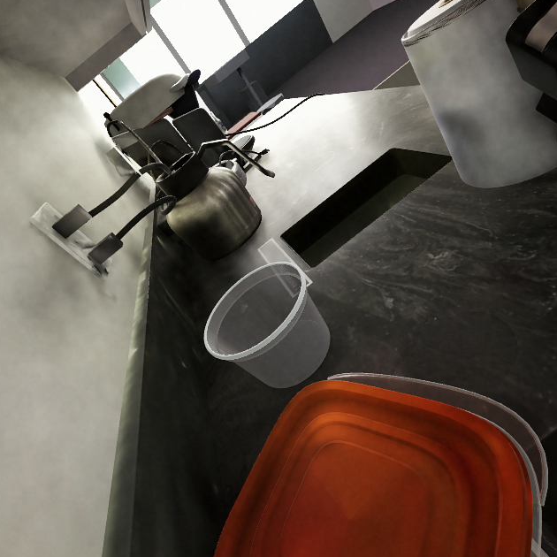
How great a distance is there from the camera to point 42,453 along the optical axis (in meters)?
0.207

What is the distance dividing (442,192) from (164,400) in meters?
0.383

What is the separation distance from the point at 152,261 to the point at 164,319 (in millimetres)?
157

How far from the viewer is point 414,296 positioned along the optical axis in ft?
1.083

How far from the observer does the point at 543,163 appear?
248 mm

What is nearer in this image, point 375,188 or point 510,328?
point 510,328

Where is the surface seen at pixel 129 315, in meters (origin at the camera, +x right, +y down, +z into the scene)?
(-0.181, 0.044, 0.420)

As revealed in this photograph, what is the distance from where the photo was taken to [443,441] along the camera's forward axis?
18.7 centimetres

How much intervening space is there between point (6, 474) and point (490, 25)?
1.223 ft

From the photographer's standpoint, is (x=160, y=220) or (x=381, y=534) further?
(x=160, y=220)

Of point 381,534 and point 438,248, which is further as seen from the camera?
point 438,248

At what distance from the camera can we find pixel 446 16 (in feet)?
0.703

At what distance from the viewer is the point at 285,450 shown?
23.7cm

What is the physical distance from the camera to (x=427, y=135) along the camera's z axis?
1.757 feet

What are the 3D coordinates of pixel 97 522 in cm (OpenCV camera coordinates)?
(-10.9, 14.6, 20.8)

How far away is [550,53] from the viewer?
143 mm

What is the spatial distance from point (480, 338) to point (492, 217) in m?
0.145
